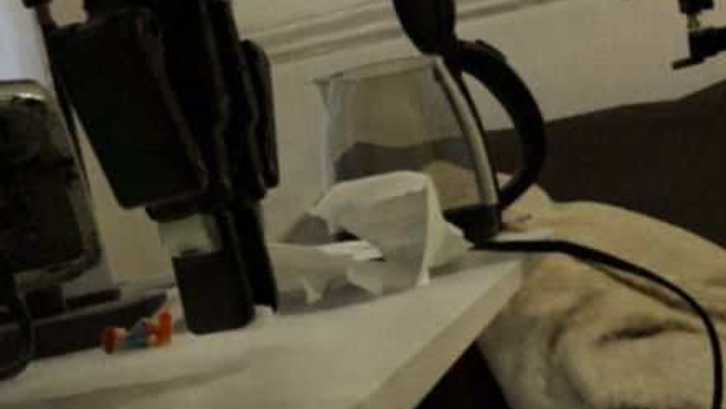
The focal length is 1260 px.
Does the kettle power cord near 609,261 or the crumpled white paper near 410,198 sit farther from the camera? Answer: My answer is the kettle power cord.
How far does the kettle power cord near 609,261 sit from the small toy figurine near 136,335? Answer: Approximately 33.8 centimeters.
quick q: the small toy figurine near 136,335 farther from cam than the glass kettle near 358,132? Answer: no
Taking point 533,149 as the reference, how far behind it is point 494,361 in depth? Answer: My estimate is 57.7 centimeters.
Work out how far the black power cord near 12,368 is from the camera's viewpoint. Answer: Somewhere near 55.1 centimeters.
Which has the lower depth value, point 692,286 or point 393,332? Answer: Point 393,332 is nearer.
